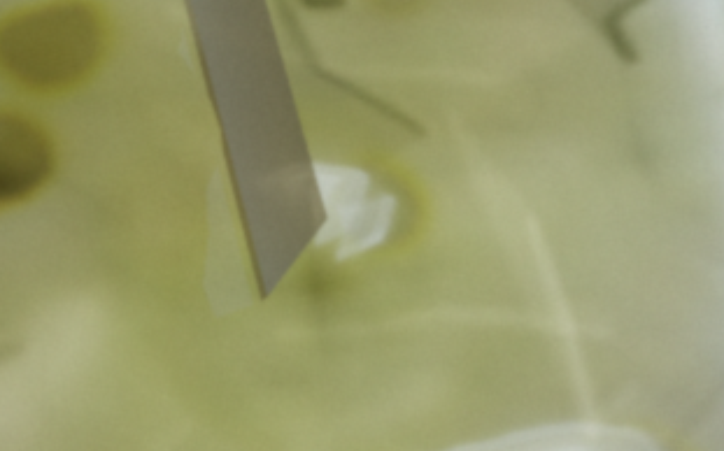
<question>What is the depth value of pixel x=366, y=12?</question>
<answer>123 mm.</answer>
<question>From the viewpoint of this shot, is pixel x=75, y=70 under 53 mm away? (yes/no)</question>
<answer>no</answer>
<question>Report the point-to-point distance between pixel x=434, y=249 and pixel x=676, y=445.</question>
<answer>About 32 mm.</answer>
<question>From this vantage point, how far off is pixel x=627, y=110?</question>
<answer>It's roughly 126 mm from the lens.</answer>
<question>Can you measure pixel x=75, y=70 to pixel x=308, y=284?</question>
<answer>approx 35 mm</answer>
<question>What is the distance between the camera and pixel x=308, y=284?</question>
<answer>About 118 mm from the camera.</answer>
<question>Estimate the camera's range to pixel x=8, y=298.</question>
<answer>The camera is 108 mm from pixel x=8, y=298.</answer>
<question>Say the depth of pixel x=434, y=249.</question>
<answer>Approximately 116 mm.</answer>
